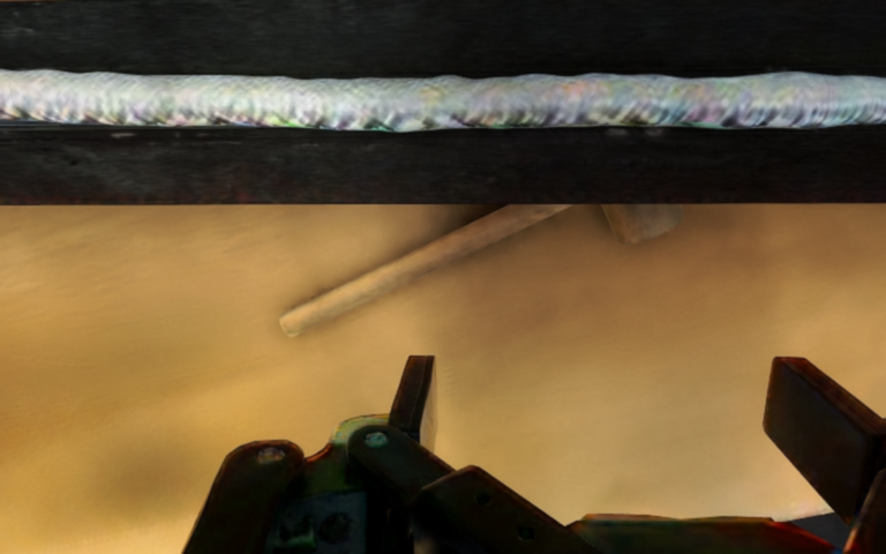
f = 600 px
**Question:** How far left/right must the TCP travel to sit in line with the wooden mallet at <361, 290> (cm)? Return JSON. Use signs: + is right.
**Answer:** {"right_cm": -8.2}

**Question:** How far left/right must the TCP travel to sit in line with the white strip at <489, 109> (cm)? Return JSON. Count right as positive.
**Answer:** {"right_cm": -2.9}

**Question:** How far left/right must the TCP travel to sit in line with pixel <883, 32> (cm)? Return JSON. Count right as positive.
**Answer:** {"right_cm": 9.3}

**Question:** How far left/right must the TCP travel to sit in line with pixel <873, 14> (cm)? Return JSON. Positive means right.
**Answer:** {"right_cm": 9.0}

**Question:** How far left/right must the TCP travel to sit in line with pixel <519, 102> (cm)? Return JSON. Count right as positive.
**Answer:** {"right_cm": -1.9}

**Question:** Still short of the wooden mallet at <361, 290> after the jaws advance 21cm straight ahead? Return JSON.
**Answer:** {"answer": false}

